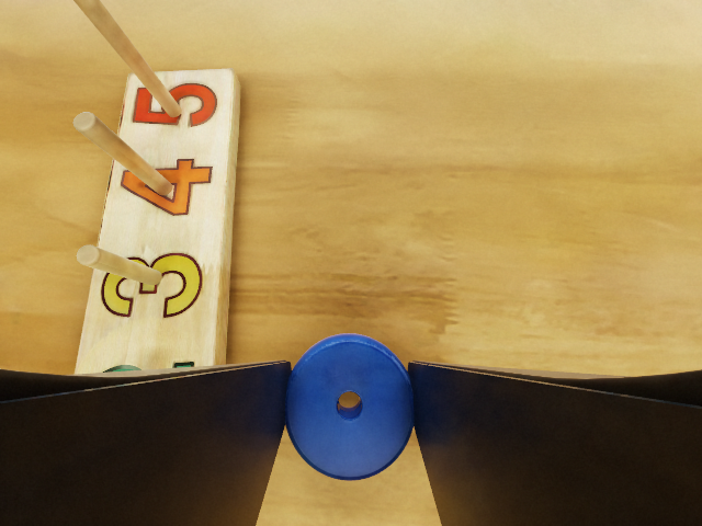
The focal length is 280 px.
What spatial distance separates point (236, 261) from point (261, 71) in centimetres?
11.1

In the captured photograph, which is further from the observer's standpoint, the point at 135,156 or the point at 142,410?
the point at 135,156

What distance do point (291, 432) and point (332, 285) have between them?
0.06 meters

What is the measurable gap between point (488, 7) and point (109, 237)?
240 mm

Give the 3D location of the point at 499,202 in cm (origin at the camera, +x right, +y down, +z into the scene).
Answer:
(7.3, -3.0, 13.5)

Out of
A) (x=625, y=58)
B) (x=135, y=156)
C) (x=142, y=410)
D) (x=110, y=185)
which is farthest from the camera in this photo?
(x=625, y=58)

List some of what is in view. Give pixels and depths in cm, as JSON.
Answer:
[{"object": "wooden peg stand", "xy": [191, 197], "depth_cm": 12.4}, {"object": "blue ring", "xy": [338, 357], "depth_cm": 8.1}]

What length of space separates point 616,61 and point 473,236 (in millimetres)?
138

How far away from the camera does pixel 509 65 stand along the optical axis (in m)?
0.15

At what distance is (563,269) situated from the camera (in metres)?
0.13

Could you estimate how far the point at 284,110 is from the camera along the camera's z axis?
14.9 cm

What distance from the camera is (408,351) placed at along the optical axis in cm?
11.8

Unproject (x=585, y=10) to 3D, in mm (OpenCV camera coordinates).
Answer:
(140, -151, 164)

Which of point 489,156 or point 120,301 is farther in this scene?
point 489,156

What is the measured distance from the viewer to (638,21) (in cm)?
16.2

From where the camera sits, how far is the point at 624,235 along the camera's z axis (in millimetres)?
130

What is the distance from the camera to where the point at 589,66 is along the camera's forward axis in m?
0.15

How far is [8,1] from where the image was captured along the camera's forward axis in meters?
0.17
